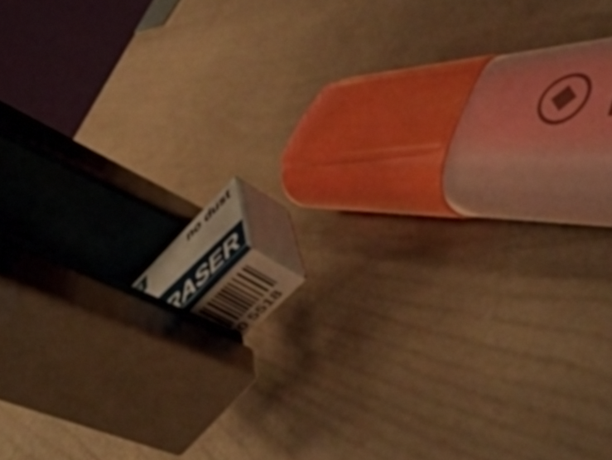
**Is point (x=247, y=122) farther from the camera than point (x=349, y=167)?**
Yes.

**is point (x=136, y=183) more distant from the lens than point (x=46, y=421)**
No.

**Report the point-to-point distance between point (x=247, y=122) and point (x=609, y=361). Use millimeters.**
122

**depth of point (x=609, y=361)
Use millimeters.**
86

**From where this photo was taken, how far away is point (x=8, y=109) in millimeters?**
107

**What is the depth value of point (x=339, y=90) in millimeters?**
128

**If I drew a straight line from point (x=349, y=167) to point (x=339, y=90), how long would it be in millimeters?**
18

